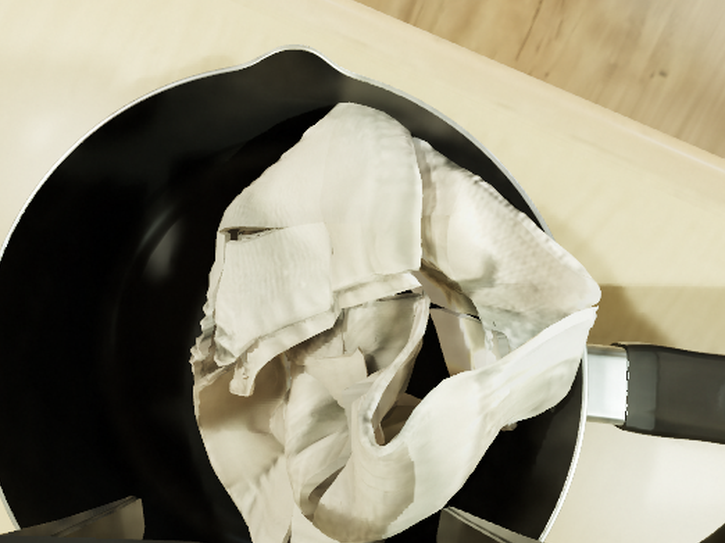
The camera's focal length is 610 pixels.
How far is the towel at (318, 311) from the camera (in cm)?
21.4
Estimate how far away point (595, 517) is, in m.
0.265
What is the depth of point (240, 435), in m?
0.265
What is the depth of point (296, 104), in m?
0.245
